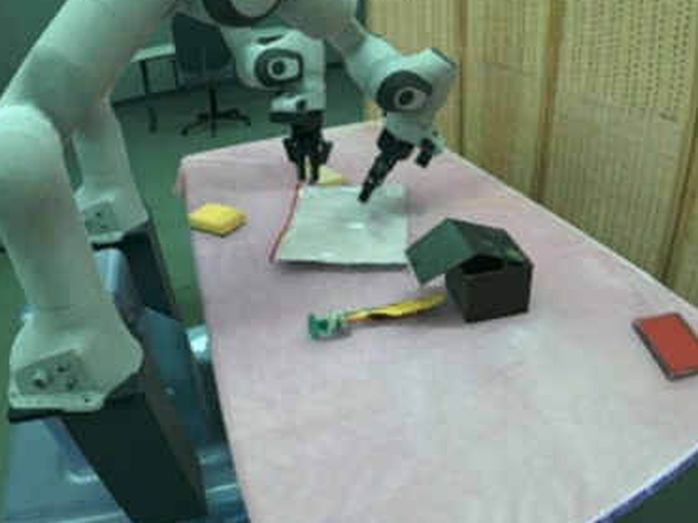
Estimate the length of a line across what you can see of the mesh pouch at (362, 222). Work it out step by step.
Real size ≈ 24.4 cm
Endpoints: (287, 221), (407, 224)
Size in the image = √((407 − 287)² + (224 − 221)²) = 120 px
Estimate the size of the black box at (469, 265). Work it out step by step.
Real size ≈ 17.5 cm
Endpoints: (436, 225), (511, 315)
Size in the image = √((511 − 436)² + (315 − 225)²) = 117 px
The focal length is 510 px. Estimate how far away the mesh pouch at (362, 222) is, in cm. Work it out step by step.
Depth = focal length × real size / size in the image = 510 × 24.4 / 120 = 103.7 cm
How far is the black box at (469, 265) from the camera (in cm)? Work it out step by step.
Depth = focal length × real size / size in the image = 510 × 17.5 / 117 = 76.3 cm
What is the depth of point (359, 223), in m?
0.99
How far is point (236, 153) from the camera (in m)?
1.44
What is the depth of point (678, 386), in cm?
56.4
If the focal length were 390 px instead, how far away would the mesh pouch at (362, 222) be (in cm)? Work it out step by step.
Depth = focal length × real size / size in the image = 390 × 24.4 / 120 = 79.3 cm
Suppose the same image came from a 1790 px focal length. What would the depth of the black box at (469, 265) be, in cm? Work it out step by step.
Depth = focal length × real size / size in the image = 1790 × 17.5 / 117 = 267.7 cm
